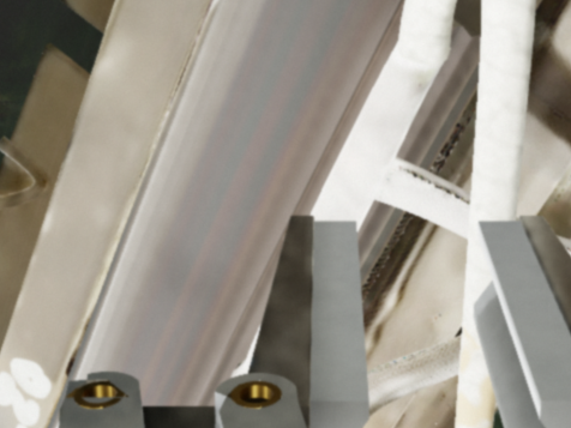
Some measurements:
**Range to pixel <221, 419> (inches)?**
I'd estimate 4.9 in.

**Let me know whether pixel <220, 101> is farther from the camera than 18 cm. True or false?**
true

